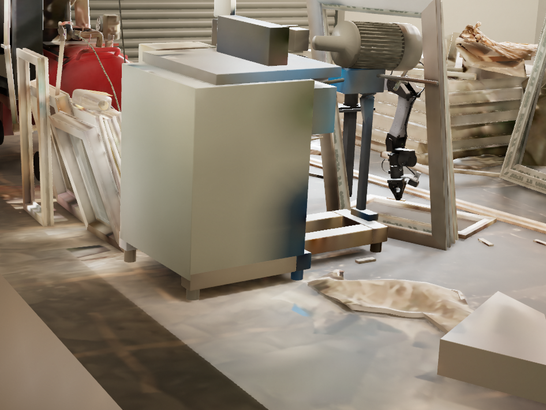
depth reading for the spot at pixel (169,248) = 3.68 m
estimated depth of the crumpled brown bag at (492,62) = 5.66 m
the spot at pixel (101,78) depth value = 4.84 m
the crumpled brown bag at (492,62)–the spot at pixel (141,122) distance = 2.52 m
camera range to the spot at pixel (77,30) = 5.11 m
